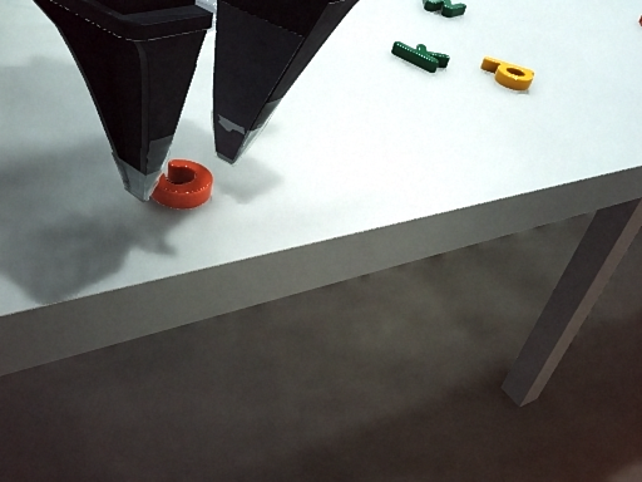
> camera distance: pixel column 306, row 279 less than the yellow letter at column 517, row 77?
Yep.
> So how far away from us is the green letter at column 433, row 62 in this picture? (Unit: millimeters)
399 mm.
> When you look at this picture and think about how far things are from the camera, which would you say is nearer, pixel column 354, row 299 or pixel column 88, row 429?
Pixel column 88, row 429.
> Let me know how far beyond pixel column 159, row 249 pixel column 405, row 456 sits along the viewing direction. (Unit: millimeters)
872 mm.
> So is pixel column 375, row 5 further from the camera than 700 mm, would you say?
Nope.
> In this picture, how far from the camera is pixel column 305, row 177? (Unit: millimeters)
283 mm.
